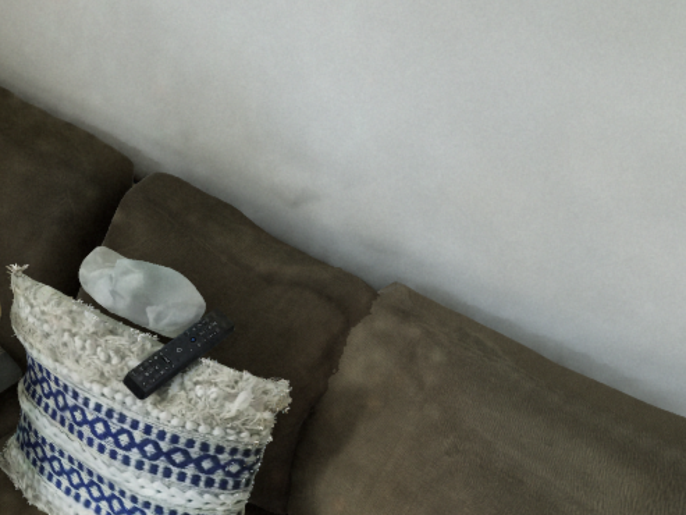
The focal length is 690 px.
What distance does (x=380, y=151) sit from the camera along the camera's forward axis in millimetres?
1113

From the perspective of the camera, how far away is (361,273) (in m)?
1.31

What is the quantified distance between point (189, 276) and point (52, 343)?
0.809 ft

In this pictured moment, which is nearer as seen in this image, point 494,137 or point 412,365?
point 494,137

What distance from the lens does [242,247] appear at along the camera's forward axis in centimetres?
122.2

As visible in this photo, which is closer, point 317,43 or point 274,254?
point 317,43

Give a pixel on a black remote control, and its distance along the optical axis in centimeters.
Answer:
(148, 379), 100.4 centimeters

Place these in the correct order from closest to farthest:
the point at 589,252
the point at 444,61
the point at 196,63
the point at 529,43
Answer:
the point at 529,43, the point at 444,61, the point at 589,252, the point at 196,63

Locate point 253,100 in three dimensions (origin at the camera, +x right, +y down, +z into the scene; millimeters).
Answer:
(-151, -266, 1180)

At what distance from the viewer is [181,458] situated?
1039mm

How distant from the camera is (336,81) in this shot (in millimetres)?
1074

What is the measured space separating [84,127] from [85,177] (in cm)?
21.3

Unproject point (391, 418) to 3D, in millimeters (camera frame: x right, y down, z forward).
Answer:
(76, 250, 1074)

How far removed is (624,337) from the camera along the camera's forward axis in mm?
1101

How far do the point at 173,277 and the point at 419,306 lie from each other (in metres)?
0.40

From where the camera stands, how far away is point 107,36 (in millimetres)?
1258

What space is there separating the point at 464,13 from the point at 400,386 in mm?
555

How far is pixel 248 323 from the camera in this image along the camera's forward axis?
3.802ft
